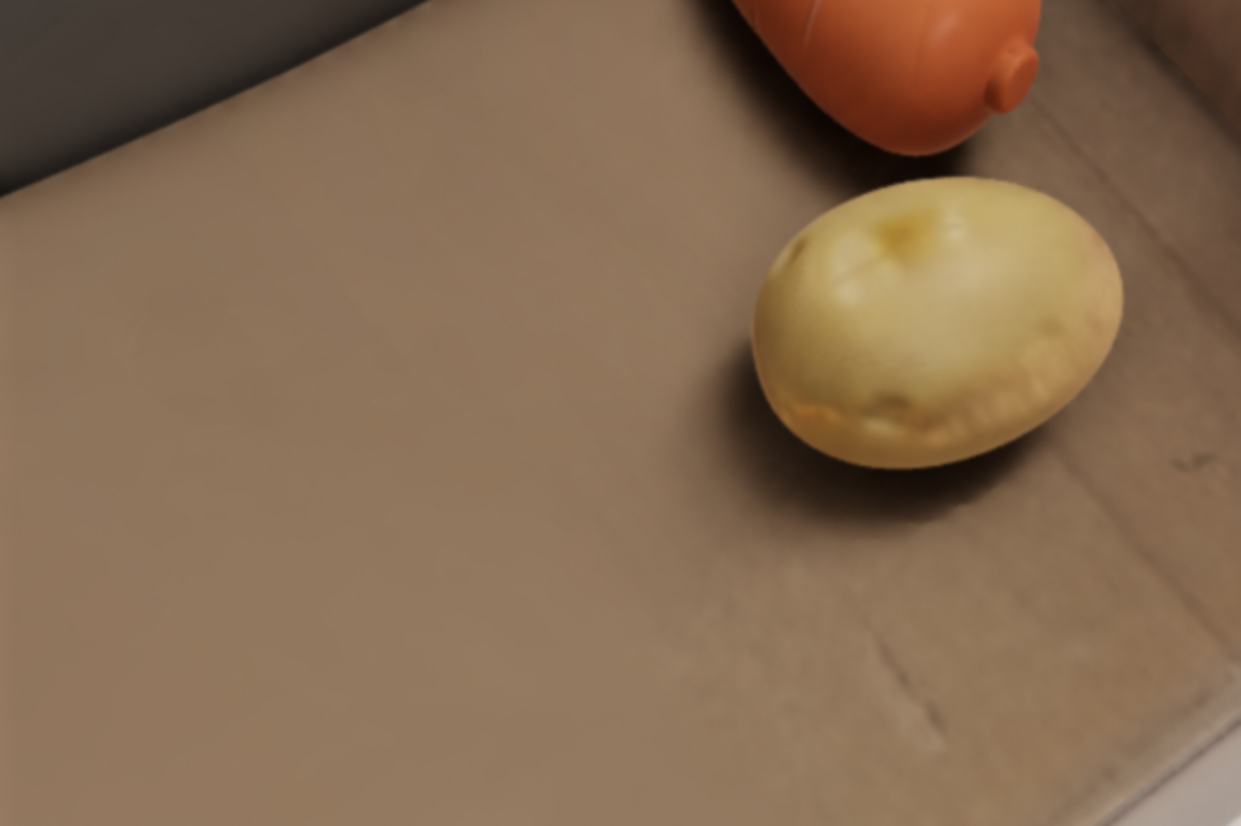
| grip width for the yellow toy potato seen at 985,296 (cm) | 4.5 |
